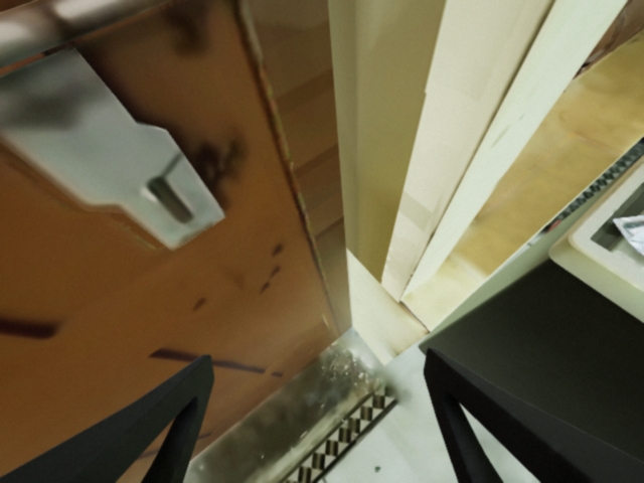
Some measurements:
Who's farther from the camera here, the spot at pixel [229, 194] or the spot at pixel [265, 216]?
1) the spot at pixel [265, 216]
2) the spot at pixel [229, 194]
1)
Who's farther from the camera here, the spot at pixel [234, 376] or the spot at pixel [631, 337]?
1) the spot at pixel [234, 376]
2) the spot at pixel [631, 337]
1)
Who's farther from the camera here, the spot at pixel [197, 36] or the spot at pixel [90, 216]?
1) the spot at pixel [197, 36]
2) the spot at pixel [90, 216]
2)
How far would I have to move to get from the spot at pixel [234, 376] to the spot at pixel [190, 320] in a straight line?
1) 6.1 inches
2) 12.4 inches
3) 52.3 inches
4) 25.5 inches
2)
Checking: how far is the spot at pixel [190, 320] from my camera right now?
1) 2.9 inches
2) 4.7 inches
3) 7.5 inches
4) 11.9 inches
4)
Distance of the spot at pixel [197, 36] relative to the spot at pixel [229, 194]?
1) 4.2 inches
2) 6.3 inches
1)
